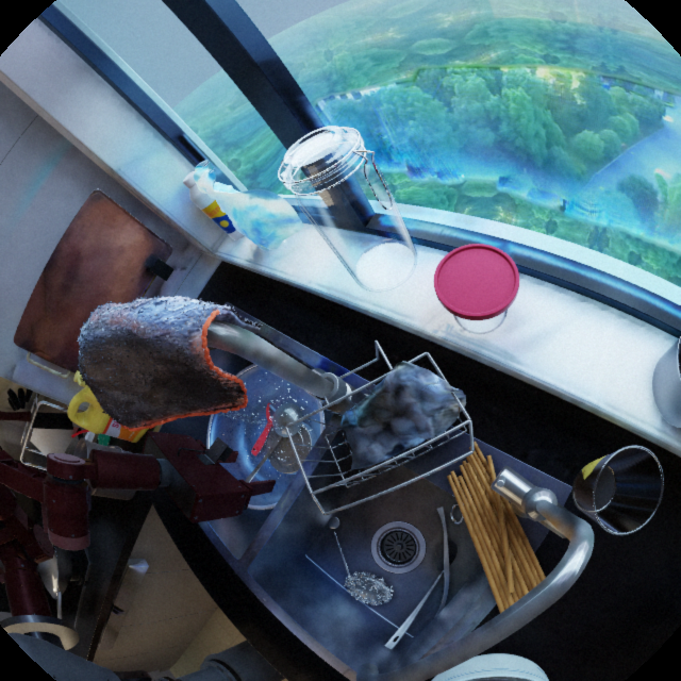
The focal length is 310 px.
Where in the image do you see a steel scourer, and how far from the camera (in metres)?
(368, 587), 0.454 metres

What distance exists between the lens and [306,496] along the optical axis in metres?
0.46

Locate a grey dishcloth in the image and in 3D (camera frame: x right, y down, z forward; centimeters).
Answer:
(395,405), at (5.7, 6.8, 30.8)

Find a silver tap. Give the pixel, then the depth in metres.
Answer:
(518, 495), 0.252 metres

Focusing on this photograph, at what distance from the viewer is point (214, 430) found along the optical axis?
28.16 inches

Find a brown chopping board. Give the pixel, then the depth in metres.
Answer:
[78,264], 0.459 metres

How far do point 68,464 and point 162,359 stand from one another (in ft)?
0.59

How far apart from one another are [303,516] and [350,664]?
28.1 centimetres

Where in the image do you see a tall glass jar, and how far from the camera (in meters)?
(331, 167), 0.240 meters

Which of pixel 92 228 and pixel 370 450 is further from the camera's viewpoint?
pixel 92 228

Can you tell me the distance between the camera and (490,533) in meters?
0.29

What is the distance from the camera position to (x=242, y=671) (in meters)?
0.38

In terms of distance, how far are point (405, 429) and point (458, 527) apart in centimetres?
31.5

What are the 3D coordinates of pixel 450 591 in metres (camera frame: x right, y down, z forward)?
(0.204, 0.465, 0.407)

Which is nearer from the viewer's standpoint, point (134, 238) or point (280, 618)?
point (280, 618)

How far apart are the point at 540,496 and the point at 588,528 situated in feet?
0.49

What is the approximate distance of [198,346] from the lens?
189 mm

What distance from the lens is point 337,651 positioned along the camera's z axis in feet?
0.97

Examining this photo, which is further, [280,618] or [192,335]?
[280,618]

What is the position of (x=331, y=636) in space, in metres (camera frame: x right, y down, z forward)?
(-0.015, 0.477, 0.327)

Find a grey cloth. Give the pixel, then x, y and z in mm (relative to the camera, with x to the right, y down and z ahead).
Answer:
[146, 386], at (-181, 43, 244)

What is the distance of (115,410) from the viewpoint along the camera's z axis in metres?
0.25

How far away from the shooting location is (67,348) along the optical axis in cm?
49.3
